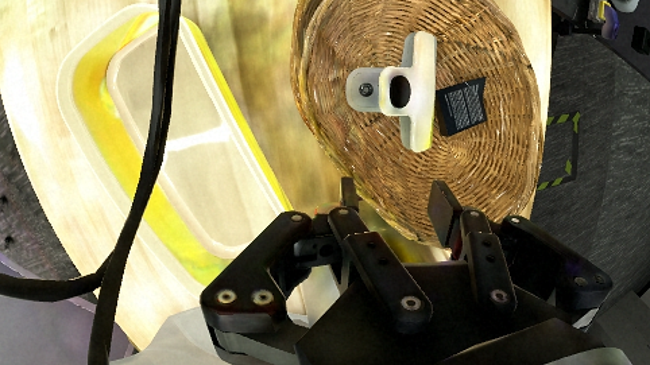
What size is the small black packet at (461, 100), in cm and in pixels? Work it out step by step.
Physical span ~ 3.8 cm
Opposite edges: (458, 83), (467, 129)
Apparent span = sqrt((467 - 458)**2 + (129 - 83)**2) = 47 px
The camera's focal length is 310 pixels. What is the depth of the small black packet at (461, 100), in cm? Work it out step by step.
Distance = focal length * physical span / apparent span = 310 * 3.8 / 47 = 25.1 cm
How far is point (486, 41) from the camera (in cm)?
20.3
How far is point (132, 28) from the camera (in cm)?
17.1
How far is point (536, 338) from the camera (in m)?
0.038
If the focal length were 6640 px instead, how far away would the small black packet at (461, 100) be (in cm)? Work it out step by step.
Distance = focal length * physical span / apparent span = 6640 * 3.8 / 47 = 536.9 cm
